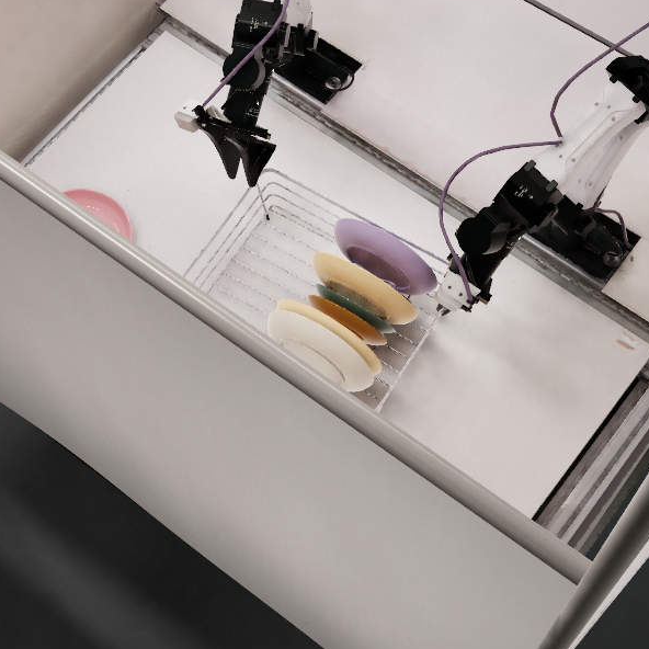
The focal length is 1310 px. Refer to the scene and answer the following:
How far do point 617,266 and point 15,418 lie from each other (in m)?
1.450

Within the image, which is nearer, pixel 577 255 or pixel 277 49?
pixel 277 49

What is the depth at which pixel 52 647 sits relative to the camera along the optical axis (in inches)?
109.68

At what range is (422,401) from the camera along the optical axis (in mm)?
2182

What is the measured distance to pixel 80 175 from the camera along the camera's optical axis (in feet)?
7.810

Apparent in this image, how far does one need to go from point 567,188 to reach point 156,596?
53.85 inches

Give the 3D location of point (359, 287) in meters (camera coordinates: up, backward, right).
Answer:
(0.058, -2.072, 0.054)

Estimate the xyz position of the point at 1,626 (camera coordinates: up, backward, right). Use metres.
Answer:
(-0.645, -2.806, -0.689)

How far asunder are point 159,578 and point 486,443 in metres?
0.998

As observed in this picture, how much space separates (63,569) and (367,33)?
4.315 feet

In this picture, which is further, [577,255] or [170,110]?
[170,110]

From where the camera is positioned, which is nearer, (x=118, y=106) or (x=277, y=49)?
(x=277, y=49)

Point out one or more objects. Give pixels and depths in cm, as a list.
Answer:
- light orange plate (333,326): 201.8 cm
- purple plate (376,249): 209.6 cm

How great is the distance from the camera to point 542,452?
7.023ft

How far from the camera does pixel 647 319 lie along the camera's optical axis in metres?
2.235

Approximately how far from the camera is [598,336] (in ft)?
7.306

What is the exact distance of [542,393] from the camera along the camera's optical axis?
2.185 m

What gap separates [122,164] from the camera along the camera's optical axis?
238.9 cm
